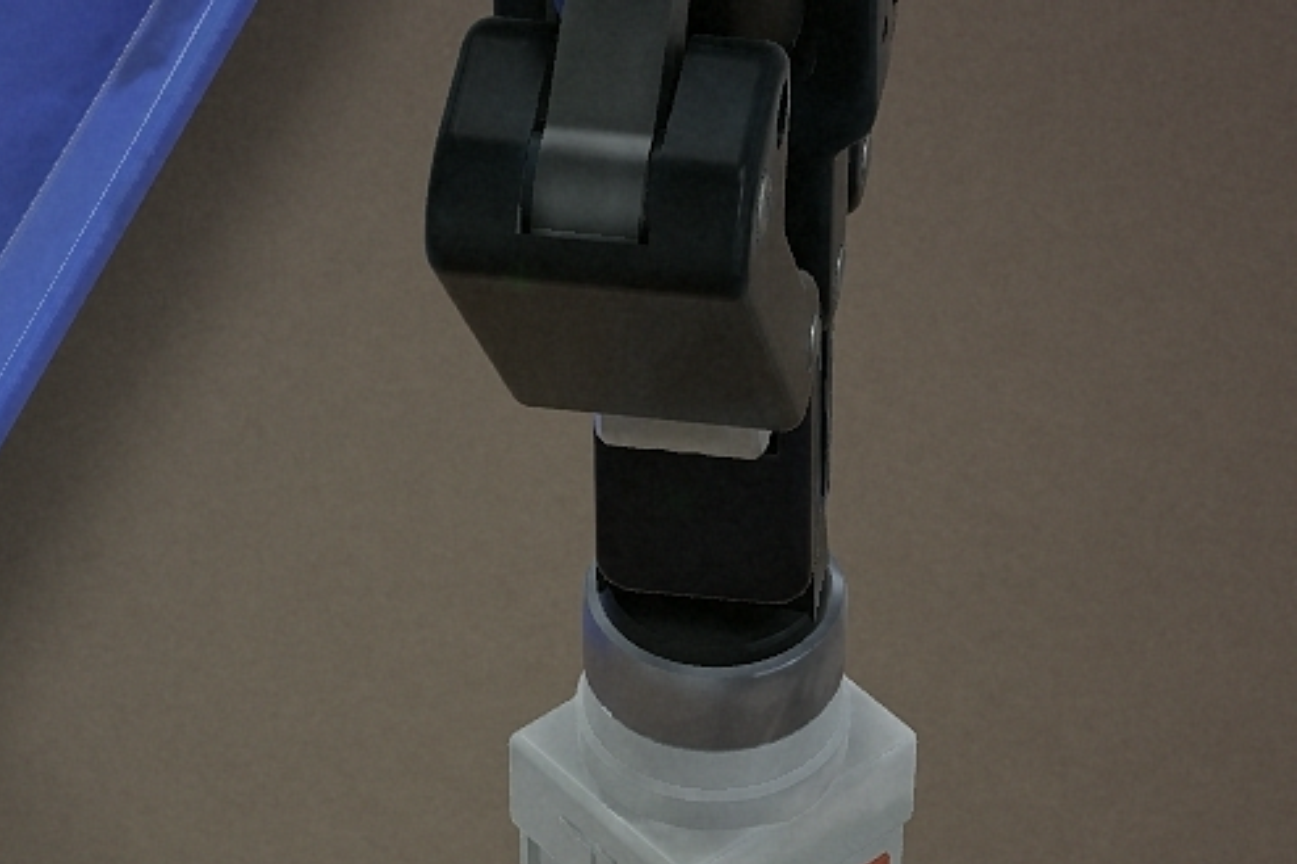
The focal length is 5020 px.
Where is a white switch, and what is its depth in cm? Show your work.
Position in the image: (725, 723)
Edge pixels: (520, 854), (916, 744)
Size in pixels = sqrt((916 - 520)^2 + (854 - 744)^2) = 411 px
Actual size: about 4.6 cm
Distance = focal length * actual size / size in pixels = 5020 * 4.6 / 411 = 56.2 cm
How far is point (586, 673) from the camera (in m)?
0.525
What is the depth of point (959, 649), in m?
0.673
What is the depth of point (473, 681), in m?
0.671
